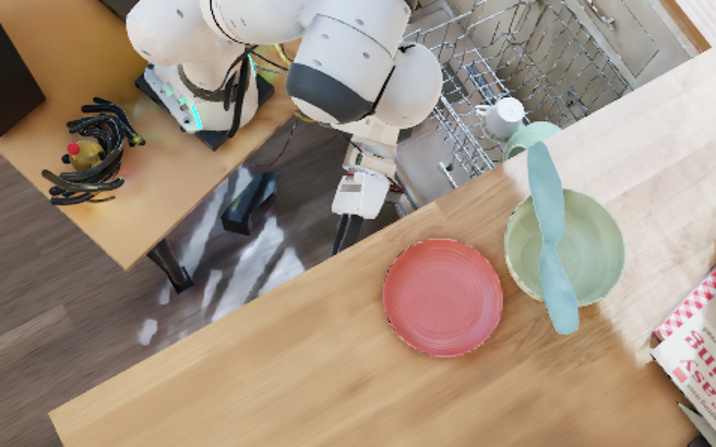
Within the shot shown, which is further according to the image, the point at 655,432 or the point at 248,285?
the point at 248,285

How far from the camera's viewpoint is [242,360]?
4.107 feet

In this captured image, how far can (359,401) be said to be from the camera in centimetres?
124.5

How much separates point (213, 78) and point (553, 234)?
610mm

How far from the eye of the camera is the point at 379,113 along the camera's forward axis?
1087 mm

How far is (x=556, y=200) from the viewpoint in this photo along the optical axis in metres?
1.261

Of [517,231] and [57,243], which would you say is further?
[57,243]

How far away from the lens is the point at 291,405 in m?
1.236

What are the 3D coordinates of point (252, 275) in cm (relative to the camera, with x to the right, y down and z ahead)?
(-29.3, 14.4, 222.7)

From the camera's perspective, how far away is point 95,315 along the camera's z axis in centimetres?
216.1

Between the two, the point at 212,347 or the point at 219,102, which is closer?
the point at 212,347

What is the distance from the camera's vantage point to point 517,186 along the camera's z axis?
54.27 inches

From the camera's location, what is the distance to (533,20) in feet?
6.417

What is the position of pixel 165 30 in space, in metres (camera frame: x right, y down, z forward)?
(-0.274, -0.275, 1.139)

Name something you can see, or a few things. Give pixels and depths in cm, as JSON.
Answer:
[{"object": "blue spatula", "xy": [563, 308], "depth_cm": 120.6}, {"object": "cabinet drawer", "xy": [608, 17], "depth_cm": 169.1}, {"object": "red checkered book", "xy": [677, 314], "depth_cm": 130.5}, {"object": "coiled black cable", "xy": [120, 128], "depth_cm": 145.4}, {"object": "red plate", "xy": [455, 314], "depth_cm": 129.6}, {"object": "emergency stop button", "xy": [80, 161], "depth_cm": 143.2}]

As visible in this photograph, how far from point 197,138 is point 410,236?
18.41 inches

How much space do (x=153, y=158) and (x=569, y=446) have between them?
890 mm

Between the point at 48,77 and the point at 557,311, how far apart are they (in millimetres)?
1032
